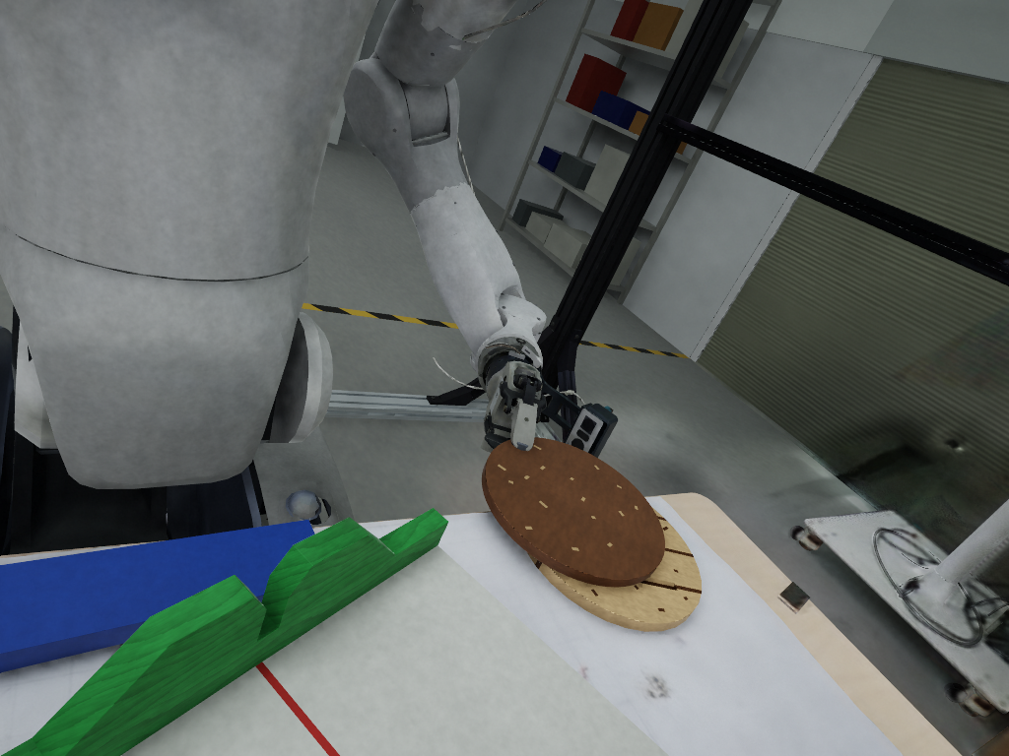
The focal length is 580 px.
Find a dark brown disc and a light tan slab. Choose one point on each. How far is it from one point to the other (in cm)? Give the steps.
Dark brown disc: pixel (595, 543), depth: about 46.6 cm
Light tan slab: pixel (664, 609), depth: about 44.7 cm
Offset across the image: about 6.8 cm
Depth offset = 46.6 - 44.7 = 1.9 cm
Distance = sqrt(offset across the image^2 + depth offset^2) = sqrt(6.8^2 + 1.9^2) = 7.1 cm
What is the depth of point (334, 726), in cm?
21.7
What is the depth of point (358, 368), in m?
1.86
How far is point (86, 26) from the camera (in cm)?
32.3
